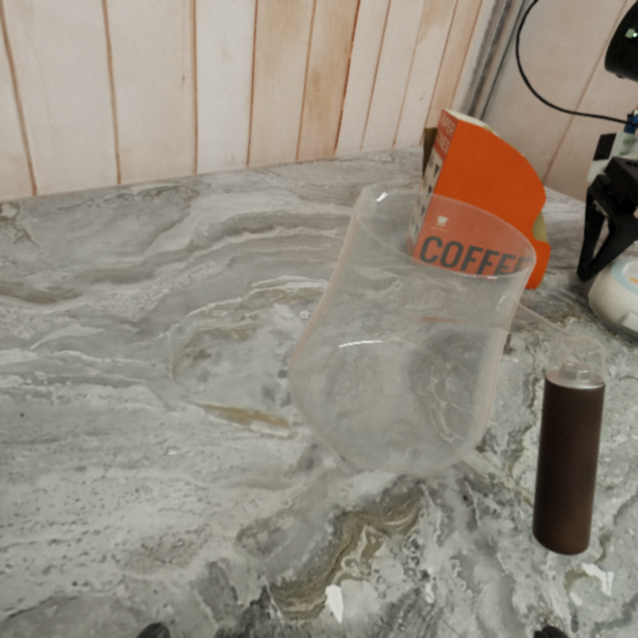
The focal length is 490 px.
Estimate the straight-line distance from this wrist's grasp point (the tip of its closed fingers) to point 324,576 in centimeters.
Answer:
11.0

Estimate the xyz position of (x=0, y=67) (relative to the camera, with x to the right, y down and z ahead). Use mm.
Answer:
(-218, -172, 337)

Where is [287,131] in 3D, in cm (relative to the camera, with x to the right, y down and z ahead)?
(-3.5, -20.7, 54.1)

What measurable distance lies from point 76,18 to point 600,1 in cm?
62.6

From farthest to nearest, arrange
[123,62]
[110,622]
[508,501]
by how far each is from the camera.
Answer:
[123,62] > [508,501] > [110,622]

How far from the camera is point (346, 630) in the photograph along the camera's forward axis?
0.18 m

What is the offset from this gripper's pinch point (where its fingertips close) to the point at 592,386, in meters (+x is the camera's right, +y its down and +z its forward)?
(0.086, -0.038, 0.077)

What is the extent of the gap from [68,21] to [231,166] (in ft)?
0.63

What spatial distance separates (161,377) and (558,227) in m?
0.48

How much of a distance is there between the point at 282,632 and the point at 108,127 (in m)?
0.39

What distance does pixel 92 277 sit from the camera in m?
0.32

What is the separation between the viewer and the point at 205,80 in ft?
1.46

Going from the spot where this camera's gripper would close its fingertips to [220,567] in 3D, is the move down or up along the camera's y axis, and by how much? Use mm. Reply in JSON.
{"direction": "down", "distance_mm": 34}

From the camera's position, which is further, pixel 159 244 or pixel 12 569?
pixel 159 244

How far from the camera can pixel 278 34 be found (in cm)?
47.7

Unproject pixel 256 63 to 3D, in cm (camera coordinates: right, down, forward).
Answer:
(-6.0, -24.6, 47.5)

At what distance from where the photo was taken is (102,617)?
166 mm

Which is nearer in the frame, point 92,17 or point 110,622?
point 110,622

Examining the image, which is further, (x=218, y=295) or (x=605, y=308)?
(x=605, y=308)

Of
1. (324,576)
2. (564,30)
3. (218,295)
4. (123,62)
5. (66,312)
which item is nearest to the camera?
(324,576)

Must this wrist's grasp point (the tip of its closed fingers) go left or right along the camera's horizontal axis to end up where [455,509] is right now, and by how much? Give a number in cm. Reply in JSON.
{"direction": "right", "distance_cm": 5.7}

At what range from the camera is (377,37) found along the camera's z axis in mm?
570

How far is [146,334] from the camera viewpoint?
0.931ft

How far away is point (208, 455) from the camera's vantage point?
225 mm

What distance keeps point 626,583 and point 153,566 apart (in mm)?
197

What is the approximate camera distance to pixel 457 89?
727 millimetres

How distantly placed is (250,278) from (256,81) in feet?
0.80
